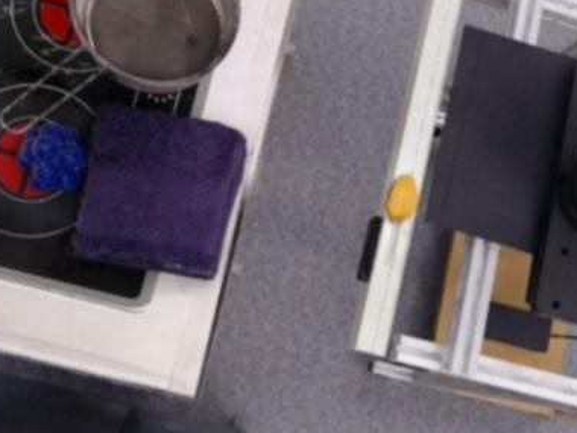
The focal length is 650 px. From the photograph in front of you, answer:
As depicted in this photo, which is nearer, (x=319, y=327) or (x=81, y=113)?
(x=81, y=113)

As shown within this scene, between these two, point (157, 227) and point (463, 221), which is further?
point (463, 221)

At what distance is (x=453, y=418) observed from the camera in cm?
113.1

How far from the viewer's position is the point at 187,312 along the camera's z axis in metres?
0.445

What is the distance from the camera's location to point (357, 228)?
1158 millimetres

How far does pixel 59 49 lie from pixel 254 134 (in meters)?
0.150

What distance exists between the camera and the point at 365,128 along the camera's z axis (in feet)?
3.923

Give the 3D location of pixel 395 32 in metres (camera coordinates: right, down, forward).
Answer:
(0.198, -0.341, 1.242)

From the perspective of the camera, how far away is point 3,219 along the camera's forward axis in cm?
42.7

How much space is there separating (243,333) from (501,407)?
479mm

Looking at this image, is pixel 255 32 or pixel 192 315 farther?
pixel 255 32

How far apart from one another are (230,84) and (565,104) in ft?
0.859

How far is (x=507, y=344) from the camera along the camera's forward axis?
3.469 feet

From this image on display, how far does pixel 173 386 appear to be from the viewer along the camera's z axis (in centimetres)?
43.4

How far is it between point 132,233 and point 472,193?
0.253 m

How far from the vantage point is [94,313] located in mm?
432

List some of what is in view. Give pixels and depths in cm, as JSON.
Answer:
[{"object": "dark purple cloth", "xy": [152, 222], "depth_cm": 43.4}, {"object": "blue grape bunch toy", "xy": [46, 143], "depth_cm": 40.8}]

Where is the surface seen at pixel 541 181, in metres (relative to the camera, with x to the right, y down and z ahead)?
(0.192, -0.026, 0.509)
